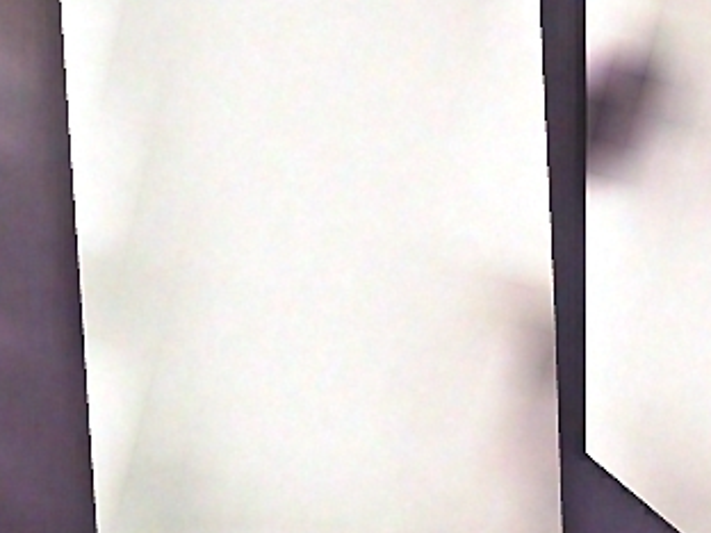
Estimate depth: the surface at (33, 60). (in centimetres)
10.9 centimetres
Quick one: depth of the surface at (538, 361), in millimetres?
111 millimetres
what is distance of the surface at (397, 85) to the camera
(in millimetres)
106 millimetres
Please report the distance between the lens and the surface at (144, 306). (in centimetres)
11.0 centimetres
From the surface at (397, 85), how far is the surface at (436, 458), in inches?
1.1 inches
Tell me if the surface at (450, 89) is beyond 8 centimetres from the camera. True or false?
True
